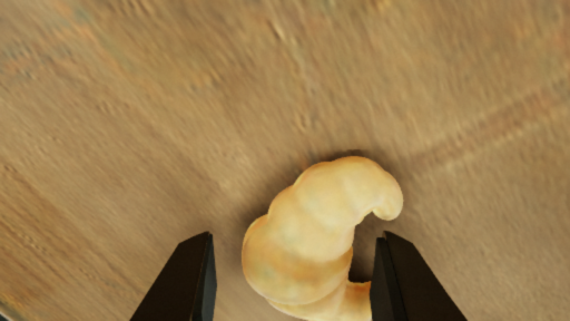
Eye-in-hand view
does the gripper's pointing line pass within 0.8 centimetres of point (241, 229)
No
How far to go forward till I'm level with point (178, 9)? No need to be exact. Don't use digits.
One centimetre
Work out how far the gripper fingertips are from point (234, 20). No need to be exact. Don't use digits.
Eight centimetres
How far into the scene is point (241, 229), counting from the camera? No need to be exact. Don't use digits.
Sixteen centimetres
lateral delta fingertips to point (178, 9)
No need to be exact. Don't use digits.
Three centimetres left
